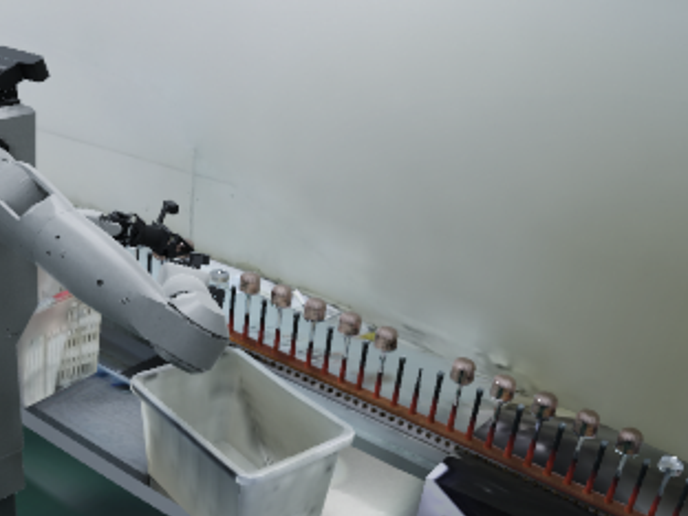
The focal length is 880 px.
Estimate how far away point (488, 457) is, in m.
1.958
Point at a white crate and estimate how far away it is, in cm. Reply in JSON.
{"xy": [237, 473], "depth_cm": 171.1}
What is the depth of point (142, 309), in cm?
133.0
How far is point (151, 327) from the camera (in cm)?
133.2
